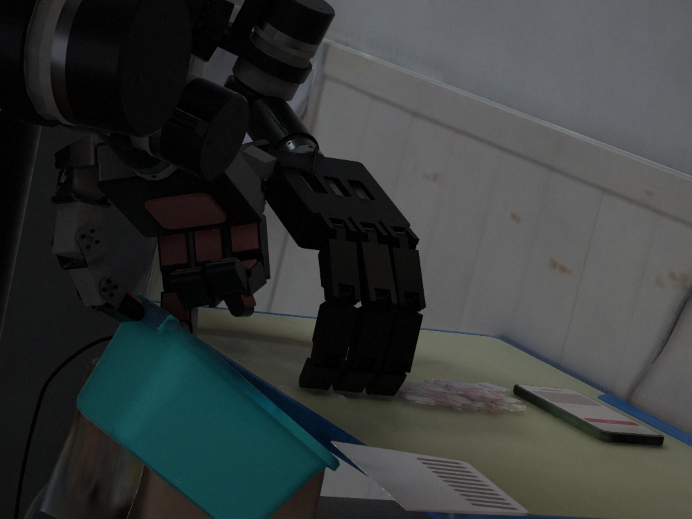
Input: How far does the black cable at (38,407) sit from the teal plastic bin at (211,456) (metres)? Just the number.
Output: 0.43
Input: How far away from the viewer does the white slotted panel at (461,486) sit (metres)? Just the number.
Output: 1.99
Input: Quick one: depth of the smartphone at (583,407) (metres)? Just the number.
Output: 2.37
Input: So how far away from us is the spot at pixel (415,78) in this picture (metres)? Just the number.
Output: 2.89
